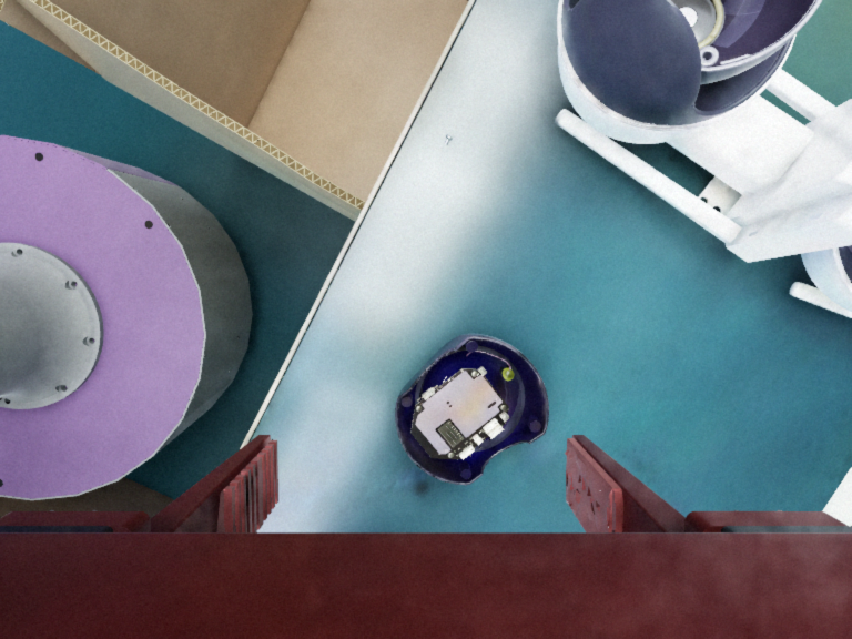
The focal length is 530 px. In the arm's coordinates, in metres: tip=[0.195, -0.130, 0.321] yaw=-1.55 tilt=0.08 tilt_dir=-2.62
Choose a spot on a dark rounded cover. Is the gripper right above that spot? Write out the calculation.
Dark rounded cover: at (464, 422)
Where the gripper would land: (412, 342)
Error right in the image ≈ 0.035 m
Error up in the image ≈ -0.051 m
Image right, in the arm's axes = (cos(yaw), sin(yaw)) = (cos(-1.55), sin(-1.55)) = (0.021, -1.000)
Image up, in the arm's axes = (-sin(yaw), cos(yaw)) = (1.000, 0.021)
Move = error right · image right + error up · image up = 0.035 · (0.021, -1.000) + (-0.051) · (1.000, 0.021) = (-0.050, -0.036) m
Target = tip + move = (0.195, -0.130) + (-0.050, -0.036) = (0.145, -0.166) m
Length of the move = √((-0.050)² + (-0.036)²) = 0.062 m
Lined up (within 0.02 m)? 0.062 ≥ 0.02, so no
